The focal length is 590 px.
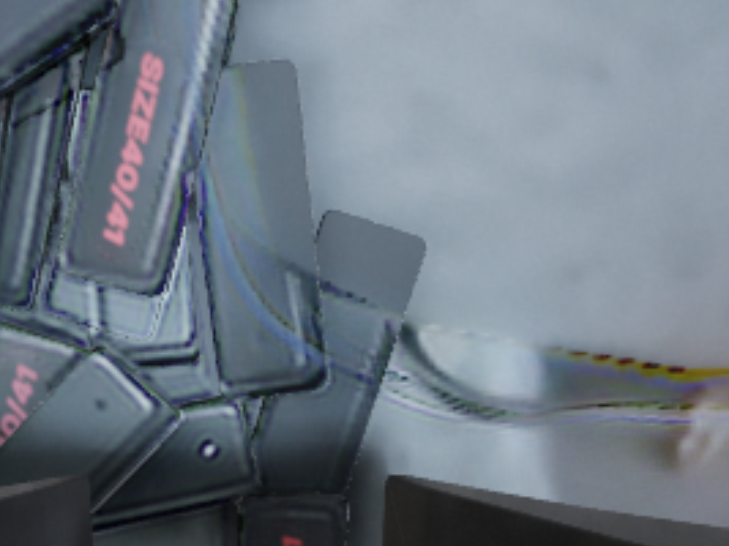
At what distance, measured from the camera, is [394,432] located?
13.4 centimetres

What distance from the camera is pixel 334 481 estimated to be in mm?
128

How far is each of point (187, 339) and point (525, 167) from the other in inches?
3.22

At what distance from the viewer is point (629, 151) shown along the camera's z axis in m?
0.143

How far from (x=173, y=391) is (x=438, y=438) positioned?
60 mm

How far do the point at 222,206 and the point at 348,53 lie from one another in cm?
4.3

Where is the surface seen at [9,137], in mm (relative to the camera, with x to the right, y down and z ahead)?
(-71, -27, 107)

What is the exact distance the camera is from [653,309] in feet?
0.480

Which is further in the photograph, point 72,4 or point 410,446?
point 410,446

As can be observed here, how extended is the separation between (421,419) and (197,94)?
0.275 ft

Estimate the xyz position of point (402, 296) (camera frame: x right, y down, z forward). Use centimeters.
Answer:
(0.7, 0.5, 13.0)

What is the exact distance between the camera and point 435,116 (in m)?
0.134

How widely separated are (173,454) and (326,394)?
0.115 feet

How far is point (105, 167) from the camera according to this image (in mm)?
109

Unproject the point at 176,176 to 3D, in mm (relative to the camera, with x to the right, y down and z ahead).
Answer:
(-37, -19, 112)

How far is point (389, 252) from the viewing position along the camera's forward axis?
12.9 centimetres

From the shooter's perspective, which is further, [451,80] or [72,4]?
[451,80]

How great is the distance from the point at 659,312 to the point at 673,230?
1.8 cm

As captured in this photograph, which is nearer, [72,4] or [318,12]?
[72,4]

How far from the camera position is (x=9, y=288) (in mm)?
109

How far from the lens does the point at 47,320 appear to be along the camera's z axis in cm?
11.6
